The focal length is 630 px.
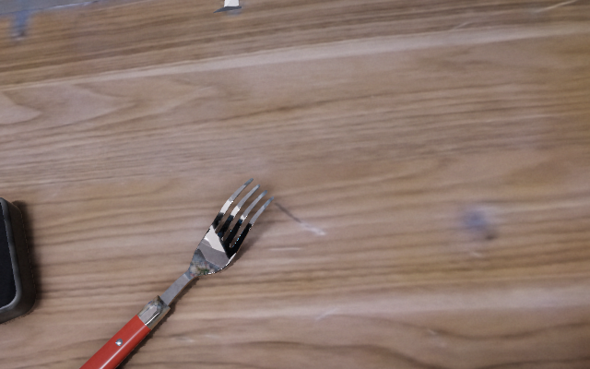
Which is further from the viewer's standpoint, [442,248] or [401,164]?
[401,164]

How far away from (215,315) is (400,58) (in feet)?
0.675

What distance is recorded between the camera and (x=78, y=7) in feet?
1.590

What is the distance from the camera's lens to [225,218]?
1.307 feet

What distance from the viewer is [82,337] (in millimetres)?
385

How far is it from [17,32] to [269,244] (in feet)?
0.885

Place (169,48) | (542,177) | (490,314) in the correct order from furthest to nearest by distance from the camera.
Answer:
(169,48) > (542,177) > (490,314)

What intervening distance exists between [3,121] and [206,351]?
23.2 cm

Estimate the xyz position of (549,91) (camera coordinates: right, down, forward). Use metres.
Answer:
(0.160, -0.058, 0.394)

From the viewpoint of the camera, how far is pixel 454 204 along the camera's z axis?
1.237 feet

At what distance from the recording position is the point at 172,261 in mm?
393

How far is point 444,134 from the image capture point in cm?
39.5

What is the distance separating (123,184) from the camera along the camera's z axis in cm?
42.0

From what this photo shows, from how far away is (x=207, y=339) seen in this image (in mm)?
371

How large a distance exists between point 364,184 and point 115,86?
0.640 feet

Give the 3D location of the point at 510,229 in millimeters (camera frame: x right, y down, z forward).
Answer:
(125, 26, 366)

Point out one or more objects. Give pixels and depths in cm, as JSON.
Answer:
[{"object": "fork", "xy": [213, 246], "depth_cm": 38.9}]

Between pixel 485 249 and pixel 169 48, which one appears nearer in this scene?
pixel 485 249
